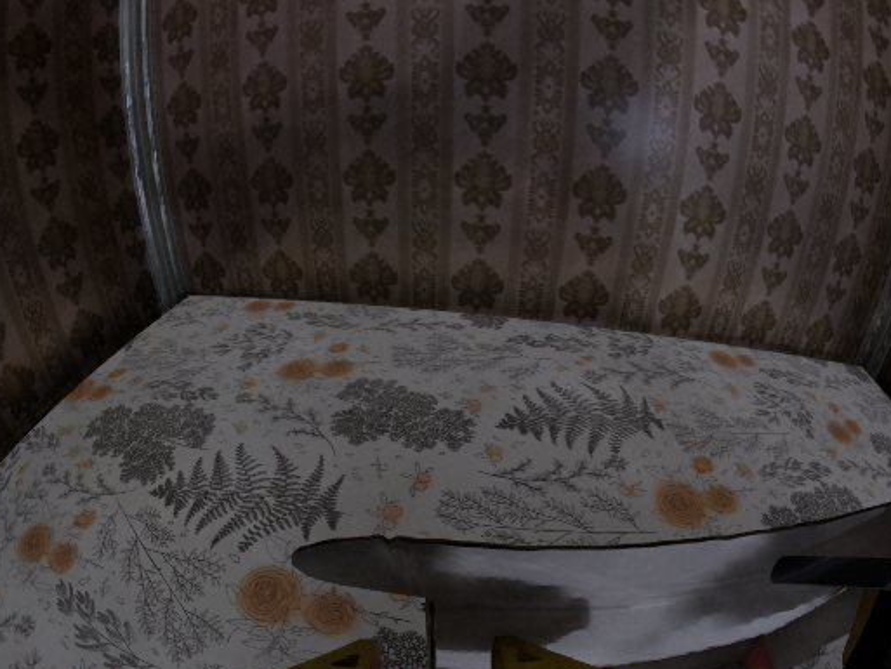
I need to move sideways to line up with the spot at 40,442, and the move is 40.2 centimetres to the left.
Getting the fingertips onto the spot at 162,647 requires moving 15.7 centimetres to the left, 11.1 centimetres down and 4.6 centimetres forward.
The spot at 356,636 sits 13.3 centimetres from the gripper's fingertips.
The along-axis distance from the fingertips to the spot at 40,442 works out to 18.9 centimetres.
